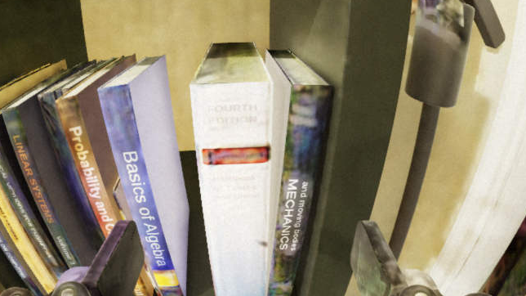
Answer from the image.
Is the thick white book at <226, 144> on the gripper's line, within 3.6 centimeters? Answer: Yes.
Work out where to send the fingers, relative to themselves, to reach the spot at <287, 231>. (Unit: cm) Just the number. Positive means right and down and forward. Answer: [3, 7, 9]
Which ways, and how much each, should the gripper shift so its fingertips land on the spot at <198, 81>? (Unit: cm) Just the number. Count right and down and forward as positive. Answer: [-3, -5, 9]
How far is it from the fingertips to the blue book at <160, 178>? (Unit: cm) Just the number. Answer: 16
How far is it from the fingertips to the dark grey book at <39, 169>? (Unit: cm) Just the number. Answer: 20
